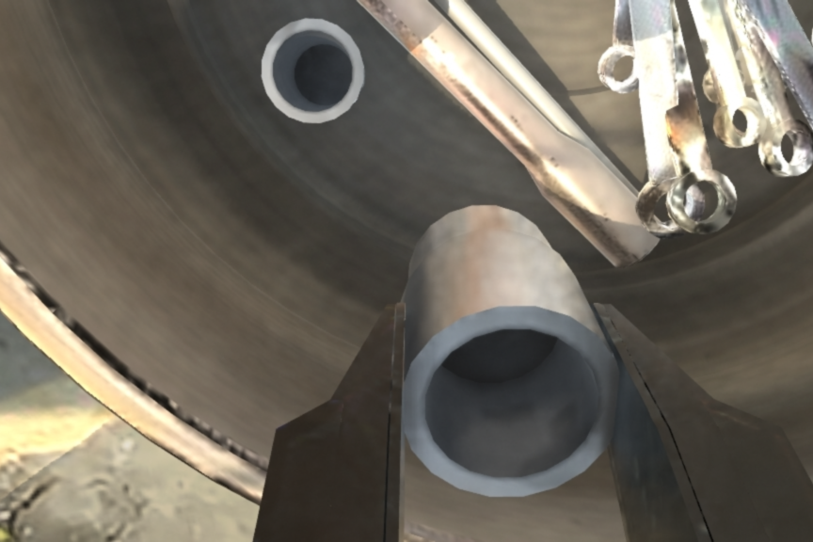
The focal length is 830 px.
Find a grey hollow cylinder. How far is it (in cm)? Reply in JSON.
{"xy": [304, 51], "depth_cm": 27.5}
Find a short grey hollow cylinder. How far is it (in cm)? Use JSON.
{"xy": [505, 362], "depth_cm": 12.3}
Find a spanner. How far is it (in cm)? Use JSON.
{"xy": [651, 20], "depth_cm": 25.9}
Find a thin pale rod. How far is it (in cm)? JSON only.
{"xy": [477, 29], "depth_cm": 27.9}
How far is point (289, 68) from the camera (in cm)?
26.0
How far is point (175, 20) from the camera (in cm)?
26.9
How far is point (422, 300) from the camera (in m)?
0.108
